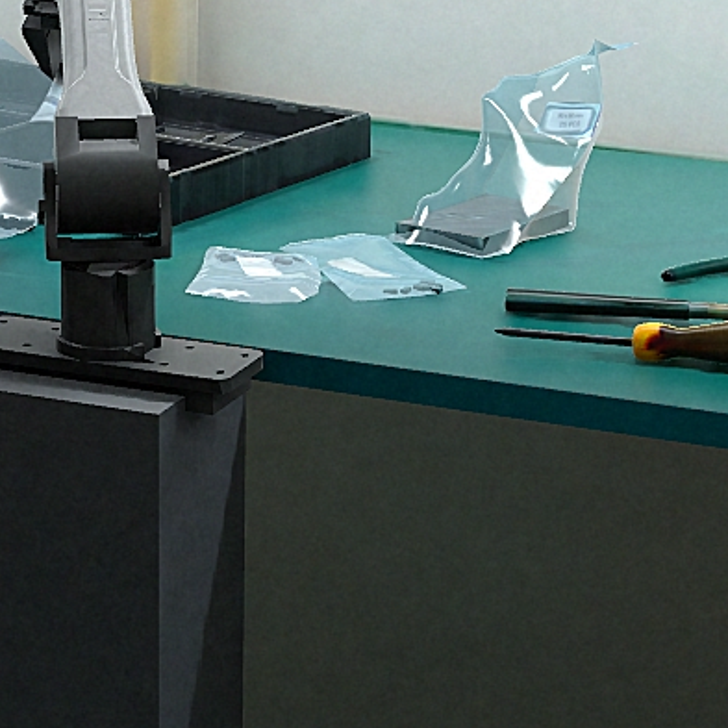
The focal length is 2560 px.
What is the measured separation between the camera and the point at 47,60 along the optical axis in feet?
7.10

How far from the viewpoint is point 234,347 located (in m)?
1.70

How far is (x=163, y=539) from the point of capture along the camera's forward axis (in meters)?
1.65

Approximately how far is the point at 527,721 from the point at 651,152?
1.13m

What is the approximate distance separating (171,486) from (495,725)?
167.9cm

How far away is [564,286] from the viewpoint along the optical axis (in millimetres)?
1913

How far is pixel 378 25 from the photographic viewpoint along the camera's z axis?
2.40m

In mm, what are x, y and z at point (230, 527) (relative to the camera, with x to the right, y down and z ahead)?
(-91, 111, 1753)

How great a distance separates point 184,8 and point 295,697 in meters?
1.16

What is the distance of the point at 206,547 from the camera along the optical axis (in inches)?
67.62

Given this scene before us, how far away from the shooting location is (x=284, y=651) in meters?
3.46

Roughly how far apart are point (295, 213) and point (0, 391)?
50.7cm

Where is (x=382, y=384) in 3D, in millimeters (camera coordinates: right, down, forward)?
(12, 14, 1722)

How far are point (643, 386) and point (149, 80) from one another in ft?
3.06

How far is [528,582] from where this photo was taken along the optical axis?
371.1 cm

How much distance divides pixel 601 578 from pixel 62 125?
218.2 centimetres

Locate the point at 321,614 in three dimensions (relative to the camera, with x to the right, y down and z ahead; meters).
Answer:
(-0.060, 0.348, 3.582)

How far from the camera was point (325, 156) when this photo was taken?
2.24 metres
